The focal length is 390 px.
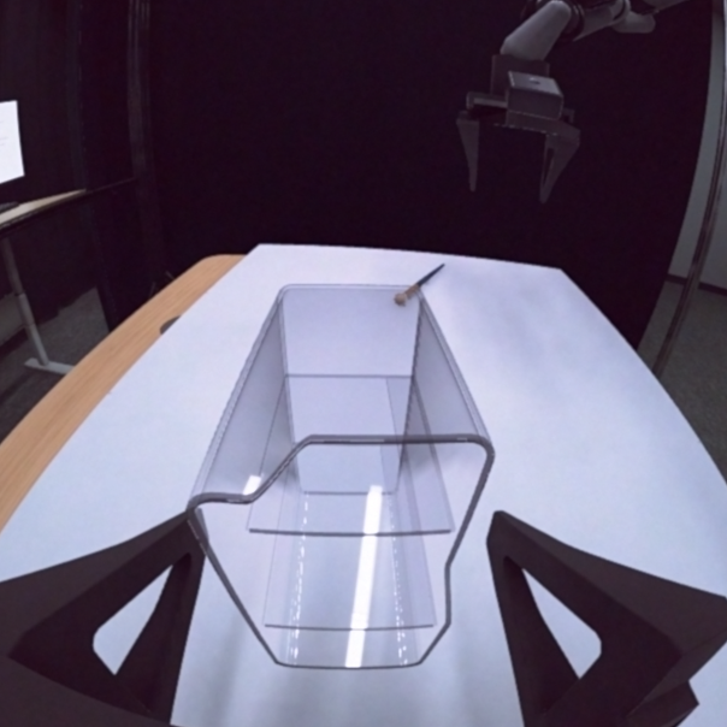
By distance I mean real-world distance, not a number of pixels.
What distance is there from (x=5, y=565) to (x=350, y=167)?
4.595ft

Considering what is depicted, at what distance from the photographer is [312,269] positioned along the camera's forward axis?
502 millimetres

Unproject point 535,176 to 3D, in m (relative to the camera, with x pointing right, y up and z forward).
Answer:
(0.606, 0.654, 1.158)

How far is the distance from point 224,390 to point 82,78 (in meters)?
1.679

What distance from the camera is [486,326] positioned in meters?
0.382

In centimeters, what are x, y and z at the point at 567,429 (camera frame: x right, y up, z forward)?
(15.1, -4.9, 25.6)

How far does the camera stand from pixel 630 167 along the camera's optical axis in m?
1.068

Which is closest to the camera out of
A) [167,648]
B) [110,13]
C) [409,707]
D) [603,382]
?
[167,648]

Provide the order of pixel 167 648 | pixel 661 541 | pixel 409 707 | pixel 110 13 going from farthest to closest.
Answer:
pixel 110 13
pixel 661 541
pixel 409 707
pixel 167 648

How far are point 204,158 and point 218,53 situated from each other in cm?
42.7

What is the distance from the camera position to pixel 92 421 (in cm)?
24.0

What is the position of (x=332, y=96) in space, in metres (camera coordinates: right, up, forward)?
(-0.101, 0.909, 1.099)

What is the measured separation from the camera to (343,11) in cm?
90.4

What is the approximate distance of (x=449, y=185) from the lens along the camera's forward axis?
48.60 inches

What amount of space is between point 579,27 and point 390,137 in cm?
102.9

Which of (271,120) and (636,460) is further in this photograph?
(271,120)

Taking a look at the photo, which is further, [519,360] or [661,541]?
[519,360]

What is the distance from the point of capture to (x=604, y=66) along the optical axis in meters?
0.845

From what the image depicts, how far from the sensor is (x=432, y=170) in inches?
47.74

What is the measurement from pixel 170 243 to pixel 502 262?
1529 mm

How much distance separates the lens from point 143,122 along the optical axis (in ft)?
3.333

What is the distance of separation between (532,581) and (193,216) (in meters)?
1.701

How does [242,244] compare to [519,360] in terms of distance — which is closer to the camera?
[519,360]
